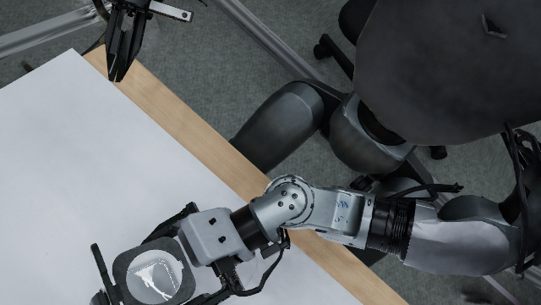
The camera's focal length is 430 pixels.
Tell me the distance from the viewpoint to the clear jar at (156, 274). About 0.532 meters
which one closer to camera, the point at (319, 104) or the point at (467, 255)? The point at (467, 255)
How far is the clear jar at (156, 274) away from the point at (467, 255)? About 0.352 meters
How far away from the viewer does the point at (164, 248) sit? About 0.475 meters
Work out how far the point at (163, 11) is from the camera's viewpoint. About 0.431 meters
